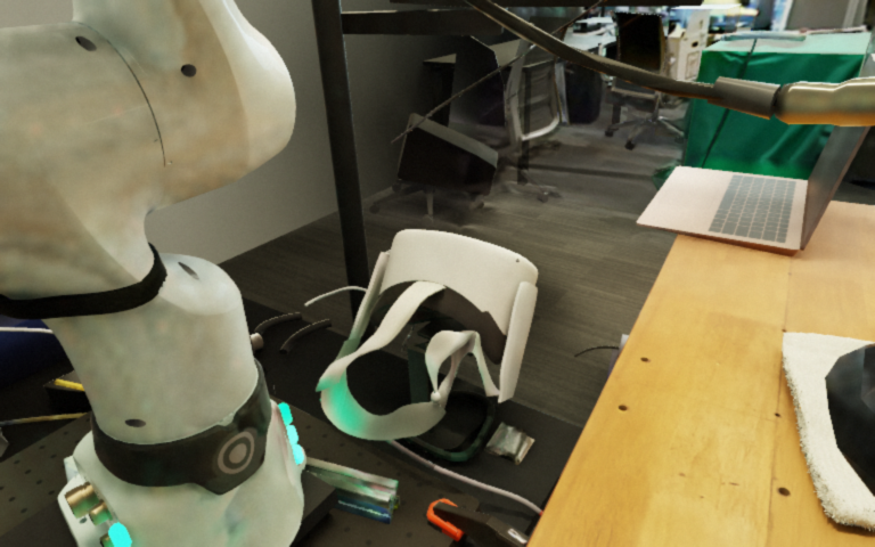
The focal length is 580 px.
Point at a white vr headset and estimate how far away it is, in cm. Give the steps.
Position in the image: (438, 259)
Edges: (391, 439), (486, 242)
Size in the image = sqrt((486 - 391)**2 + (439 - 242)**2) = 219 px
Physical size ~ 20.5 cm
Distance = focal length * physical size / size in the image = 580 * 20.5 / 219 = 54.3 cm
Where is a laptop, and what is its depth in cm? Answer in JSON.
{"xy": [718, 211], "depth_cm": 88.2}
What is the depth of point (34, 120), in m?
0.259
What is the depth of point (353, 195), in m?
0.778
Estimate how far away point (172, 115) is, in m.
0.311
